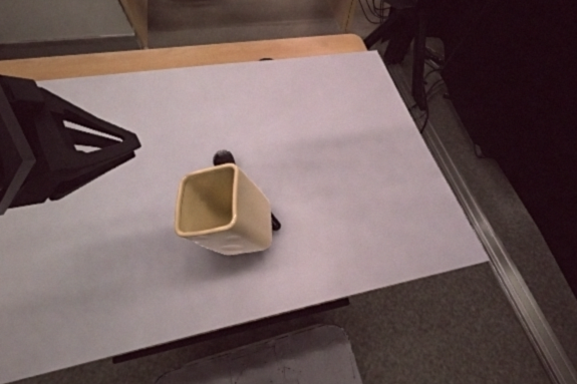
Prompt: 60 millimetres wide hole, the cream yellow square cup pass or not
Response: no

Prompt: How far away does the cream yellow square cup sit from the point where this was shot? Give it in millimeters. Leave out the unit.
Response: 272

